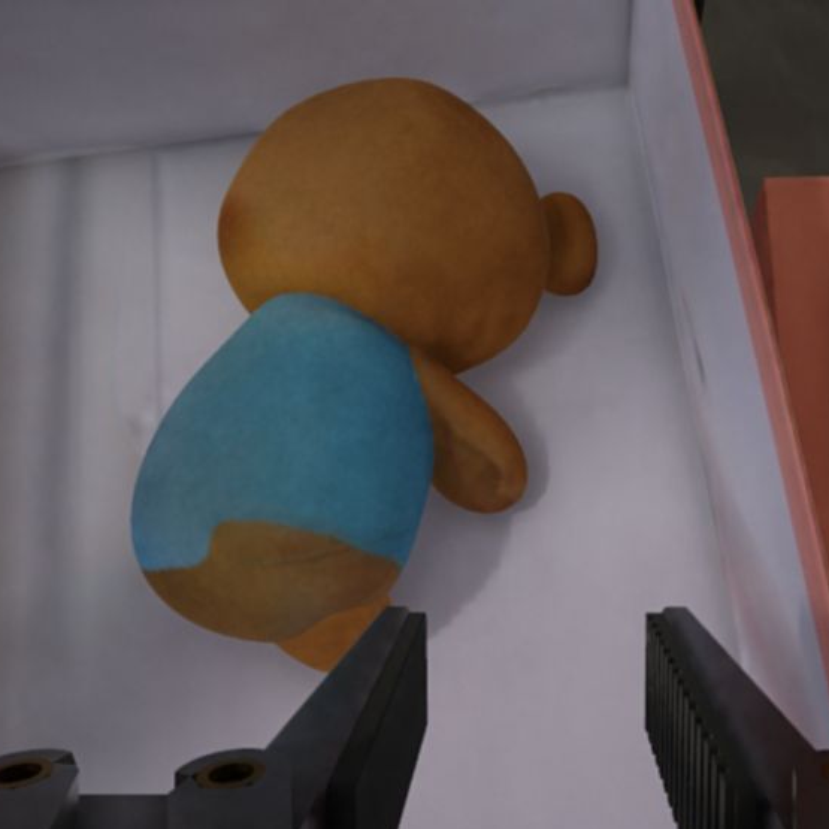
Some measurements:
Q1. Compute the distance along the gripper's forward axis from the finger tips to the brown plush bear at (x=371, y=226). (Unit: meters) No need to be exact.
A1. 0.12 m

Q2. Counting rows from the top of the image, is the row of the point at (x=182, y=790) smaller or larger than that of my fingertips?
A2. larger

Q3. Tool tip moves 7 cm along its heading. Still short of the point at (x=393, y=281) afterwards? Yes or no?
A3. yes

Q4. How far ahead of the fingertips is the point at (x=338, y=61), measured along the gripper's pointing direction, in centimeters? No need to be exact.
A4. 20 cm

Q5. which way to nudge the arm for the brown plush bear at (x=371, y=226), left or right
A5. left

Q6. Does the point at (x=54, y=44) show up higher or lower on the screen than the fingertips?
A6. higher

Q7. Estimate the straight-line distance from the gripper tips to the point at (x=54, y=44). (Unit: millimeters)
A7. 293 mm

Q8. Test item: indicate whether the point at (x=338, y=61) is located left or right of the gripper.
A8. left

